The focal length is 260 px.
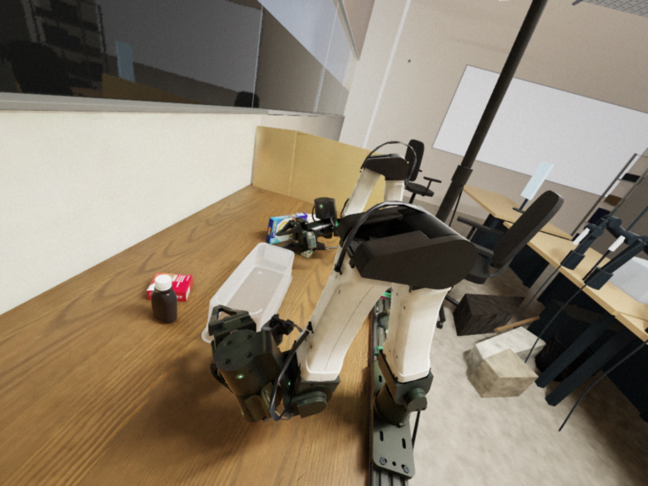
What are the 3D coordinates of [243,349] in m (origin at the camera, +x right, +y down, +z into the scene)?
(-0.098, 0.130, 0.314)

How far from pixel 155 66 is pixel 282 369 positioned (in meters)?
0.852

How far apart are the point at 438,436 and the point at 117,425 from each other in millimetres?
1386

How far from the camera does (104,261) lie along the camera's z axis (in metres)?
0.689

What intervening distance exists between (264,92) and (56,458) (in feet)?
4.972

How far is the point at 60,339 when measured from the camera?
0.487m

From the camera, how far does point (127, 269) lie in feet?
2.237

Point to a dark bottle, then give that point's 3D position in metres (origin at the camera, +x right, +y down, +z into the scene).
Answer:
(165, 299), at (-0.330, 0.116, 0.536)

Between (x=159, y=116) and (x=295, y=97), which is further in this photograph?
(x=295, y=97)

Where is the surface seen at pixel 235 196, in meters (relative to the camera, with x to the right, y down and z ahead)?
(-0.440, -0.232, 1.283)

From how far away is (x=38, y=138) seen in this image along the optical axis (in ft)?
1.555

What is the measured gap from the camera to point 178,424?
41.8 cm

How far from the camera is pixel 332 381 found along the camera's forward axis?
34.2 cm

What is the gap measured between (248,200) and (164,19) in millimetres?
709

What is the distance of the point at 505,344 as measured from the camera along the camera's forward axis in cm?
172.4

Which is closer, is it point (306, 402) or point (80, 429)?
point (306, 402)

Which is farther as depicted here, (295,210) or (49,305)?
(295,210)

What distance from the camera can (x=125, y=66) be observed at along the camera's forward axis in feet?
2.050
